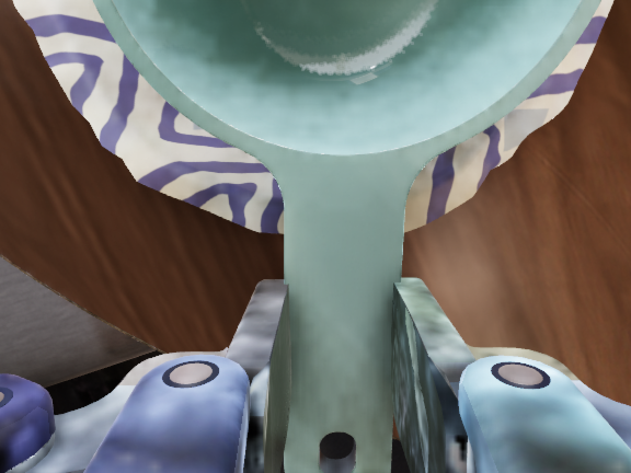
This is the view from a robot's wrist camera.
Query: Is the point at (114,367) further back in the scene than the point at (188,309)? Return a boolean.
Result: True
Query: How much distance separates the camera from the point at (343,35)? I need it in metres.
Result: 0.124
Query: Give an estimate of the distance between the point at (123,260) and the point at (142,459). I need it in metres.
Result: 0.138
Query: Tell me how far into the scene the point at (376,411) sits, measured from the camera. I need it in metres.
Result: 0.095
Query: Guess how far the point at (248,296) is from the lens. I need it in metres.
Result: 0.164
